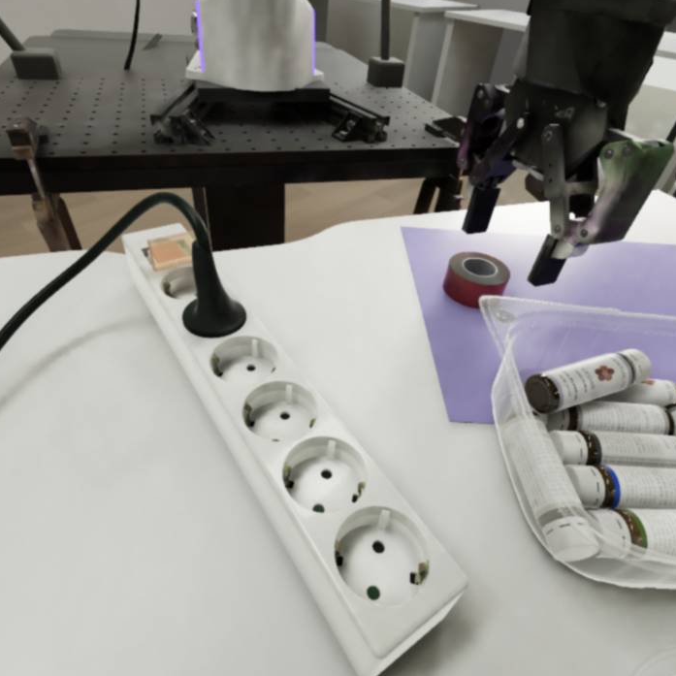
which one is more distant the white power strip located at (367, 566) or the black power cable located at (11, 324) The black power cable.
which one is more distant pixel (564, 247) or pixel (295, 169) Pixel (295, 169).
which one is more distant pixel (432, 580) or the small white bottle located at (594, 370) The small white bottle located at (594, 370).
which one is more distant pixel (151, 406) or pixel (434, 656) Pixel (151, 406).
If I'm looking through this camera, how far away is pixel (338, 136), in inches? 22.5 inches.
how about pixel (333, 135), is it farther than 30 inches from the camera
True or false? False.
